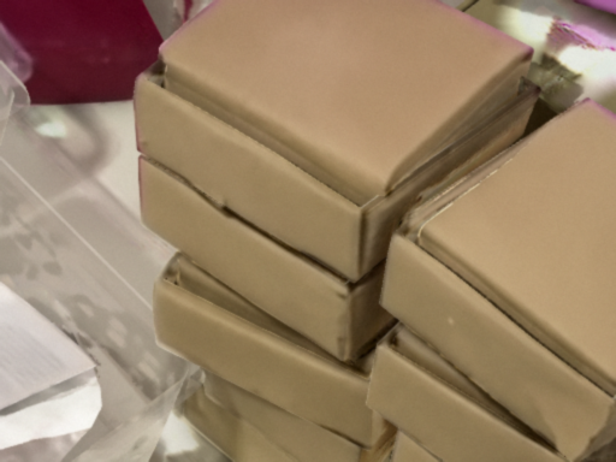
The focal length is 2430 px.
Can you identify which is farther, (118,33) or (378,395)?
(118,33)

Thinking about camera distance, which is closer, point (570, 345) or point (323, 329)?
point (570, 345)

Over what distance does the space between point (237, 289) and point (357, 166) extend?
74mm

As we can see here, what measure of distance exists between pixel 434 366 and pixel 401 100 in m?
0.073

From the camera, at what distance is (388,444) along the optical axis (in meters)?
0.743

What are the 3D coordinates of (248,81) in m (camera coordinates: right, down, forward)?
(-0.016, -0.041, 0.661)

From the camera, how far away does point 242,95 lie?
65.7 centimetres

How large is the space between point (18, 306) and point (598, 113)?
0.213 m

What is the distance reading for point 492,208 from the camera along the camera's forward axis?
25.32 inches

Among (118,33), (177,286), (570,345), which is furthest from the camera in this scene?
(118,33)

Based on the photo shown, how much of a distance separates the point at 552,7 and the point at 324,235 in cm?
12.9

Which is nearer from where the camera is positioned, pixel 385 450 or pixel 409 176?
pixel 409 176

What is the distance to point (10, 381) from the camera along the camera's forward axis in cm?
74.4

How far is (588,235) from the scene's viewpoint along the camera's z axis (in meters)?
0.639

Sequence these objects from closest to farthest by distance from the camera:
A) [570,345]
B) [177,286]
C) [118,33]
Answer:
[570,345] → [177,286] → [118,33]

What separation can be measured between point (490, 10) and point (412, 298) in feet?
0.410

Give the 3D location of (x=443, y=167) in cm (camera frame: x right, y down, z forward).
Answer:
(3.6, -1.7, 65.5)

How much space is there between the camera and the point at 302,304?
2.225 feet

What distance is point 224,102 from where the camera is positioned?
660 millimetres

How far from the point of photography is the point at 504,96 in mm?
678

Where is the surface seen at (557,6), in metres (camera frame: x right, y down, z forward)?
(0.076, -0.068, 0.736)

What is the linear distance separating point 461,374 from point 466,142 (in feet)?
0.206

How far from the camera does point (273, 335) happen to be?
69.3cm
